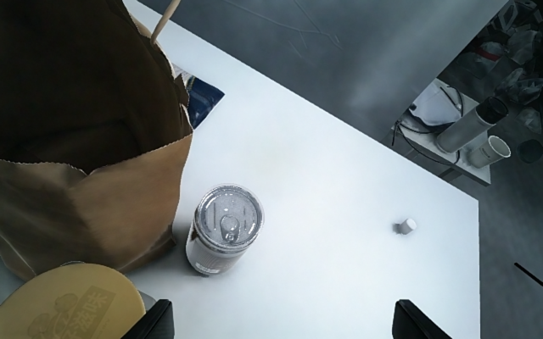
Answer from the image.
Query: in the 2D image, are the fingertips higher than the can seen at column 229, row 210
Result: No
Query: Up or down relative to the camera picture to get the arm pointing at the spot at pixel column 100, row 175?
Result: Up
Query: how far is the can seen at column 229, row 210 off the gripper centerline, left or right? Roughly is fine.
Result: Left 5 centimetres
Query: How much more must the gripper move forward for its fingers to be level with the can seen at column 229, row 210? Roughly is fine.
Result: 16 centimetres
